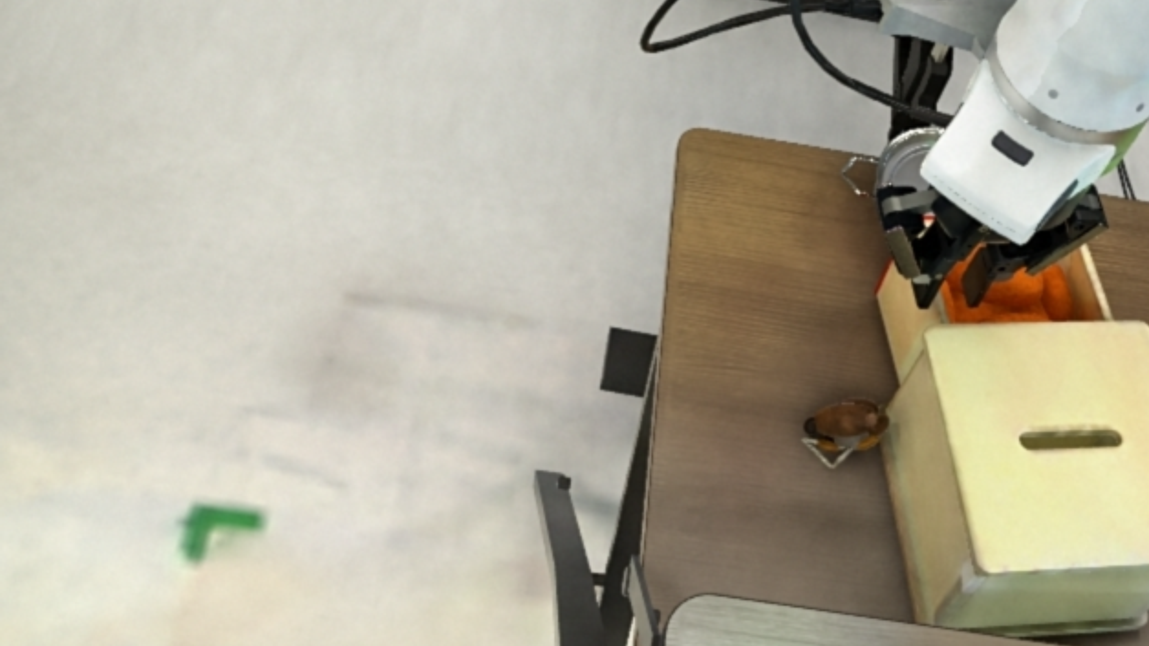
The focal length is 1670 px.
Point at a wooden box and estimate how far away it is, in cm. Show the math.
Position in the image: (1034, 480)
Opposite edges: (1038, 322), (1058, 634)
Apparent size = √((1058 − 1038)² + (634 − 322)²) = 313 px
Actual size ≈ 18.9 cm
Distance from the camera = focal length × actual size ÷ apparent size = 1670 × 18.9 ÷ 313 = 100.8 cm
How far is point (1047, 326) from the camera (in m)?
1.01
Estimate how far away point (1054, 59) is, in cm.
79.4
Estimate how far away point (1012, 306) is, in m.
1.07
